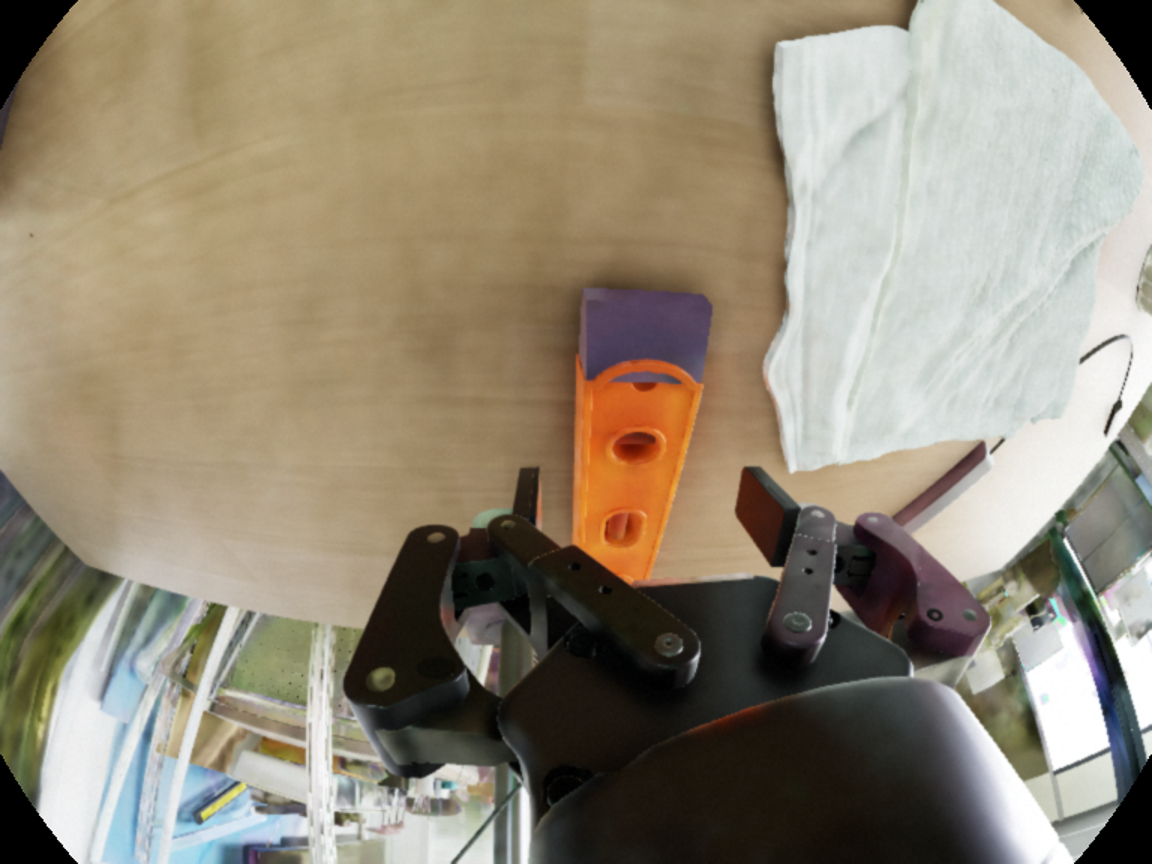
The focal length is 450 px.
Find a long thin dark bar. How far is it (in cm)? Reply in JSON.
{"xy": [972, 464], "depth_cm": 21.7}
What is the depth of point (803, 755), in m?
0.032
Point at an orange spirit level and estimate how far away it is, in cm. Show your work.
Position in the image: (632, 462)
Edge pixels: (574, 430), (688, 441)
Apparent size = sqrt((688 - 574)^2 + (441 - 430)^2) = 115 px
Real size: about 4.6 cm
Depth = focal length * real size / apparent size = 450 * 4.6 / 115 = 18.0 cm
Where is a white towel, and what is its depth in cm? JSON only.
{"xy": [1001, 156], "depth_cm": 9.2}
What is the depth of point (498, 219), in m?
0.130
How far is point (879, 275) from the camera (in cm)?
13.4
